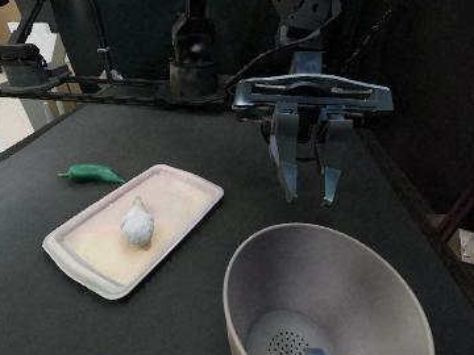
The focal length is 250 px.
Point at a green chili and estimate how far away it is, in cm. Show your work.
Pixel: (98, 170)
Edge pixels: (57, 174), (115, 174)
Size in pixels = 115 - 57 = 58 px
Physical size ≈ 9.2 cm
Distance from the camera = focal length · physical size / size in pixels = 250 · 9.2 / 58 = 39.7 cm
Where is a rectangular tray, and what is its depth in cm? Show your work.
Pixel: (95, 233)
Edge pixels: (73, 278), (181, 171)
Size in pixels = √((181 - 73)² + (278 - 171)²) = 152 px
Physical size ≈ 21.9 cm
Distance from the camera = focal length · physical size / size in pixels = 250 · 21.9 / 152 = 36.0 cm
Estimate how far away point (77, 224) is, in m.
0.347
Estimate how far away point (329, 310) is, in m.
0.235
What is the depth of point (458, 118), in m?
0.368
